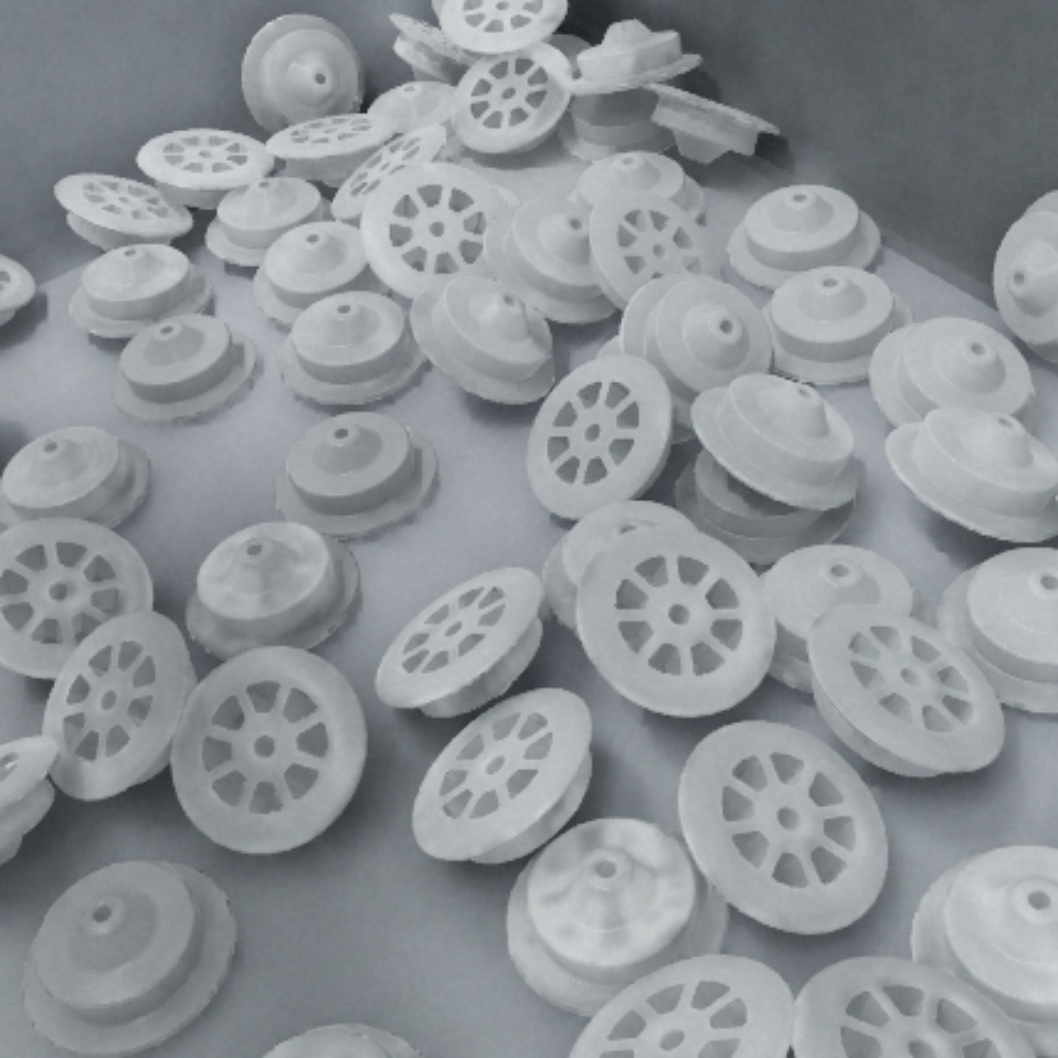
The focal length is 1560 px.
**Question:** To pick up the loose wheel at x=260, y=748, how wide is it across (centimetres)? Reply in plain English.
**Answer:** About 2.8 centimetres across.

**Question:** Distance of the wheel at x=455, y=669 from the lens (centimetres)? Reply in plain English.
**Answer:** It's about 21.3 centimetres away.

